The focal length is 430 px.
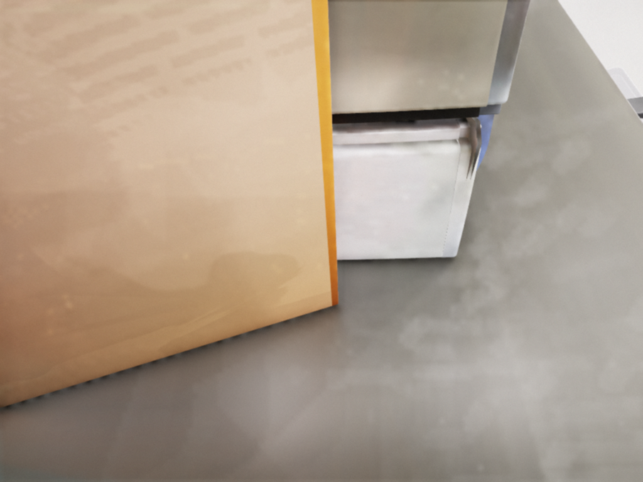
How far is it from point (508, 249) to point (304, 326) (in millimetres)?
70

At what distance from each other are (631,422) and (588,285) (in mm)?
39

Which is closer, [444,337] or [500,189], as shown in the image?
[444,337]

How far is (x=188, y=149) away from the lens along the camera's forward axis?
0.064 meters

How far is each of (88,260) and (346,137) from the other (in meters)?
0.061

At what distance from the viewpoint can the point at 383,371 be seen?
117mm

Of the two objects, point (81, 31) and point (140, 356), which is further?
point (140, 356)

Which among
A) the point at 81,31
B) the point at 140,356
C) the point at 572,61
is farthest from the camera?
the point at 572,61

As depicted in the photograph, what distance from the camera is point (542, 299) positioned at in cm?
12.6

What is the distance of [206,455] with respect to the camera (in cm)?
10.7

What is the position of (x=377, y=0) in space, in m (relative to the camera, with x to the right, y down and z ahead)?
(0.010, -0.042, 0.075)

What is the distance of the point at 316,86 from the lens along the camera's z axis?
0.062 meters

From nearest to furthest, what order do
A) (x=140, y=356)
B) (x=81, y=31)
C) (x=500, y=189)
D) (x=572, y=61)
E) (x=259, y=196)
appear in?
(x=81, y=31) < (x=259, y=196) < (x=140, y=356) < (x=500, y=189) < (x=572, y=61)

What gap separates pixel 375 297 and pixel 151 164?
0.275 feet

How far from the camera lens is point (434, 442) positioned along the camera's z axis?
0.344ft

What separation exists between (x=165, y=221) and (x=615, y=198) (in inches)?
5.84

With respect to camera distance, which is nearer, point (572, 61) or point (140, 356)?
point (140, 356)

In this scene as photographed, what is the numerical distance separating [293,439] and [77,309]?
0.197 ft

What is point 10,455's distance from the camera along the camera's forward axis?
0.111 m

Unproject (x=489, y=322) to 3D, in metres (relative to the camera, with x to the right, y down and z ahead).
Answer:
(0.049, 0.024, 0.123)

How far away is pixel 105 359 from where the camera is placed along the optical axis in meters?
0.113

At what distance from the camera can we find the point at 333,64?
84 mm

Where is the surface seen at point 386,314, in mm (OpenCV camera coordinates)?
(19, 22, 127)
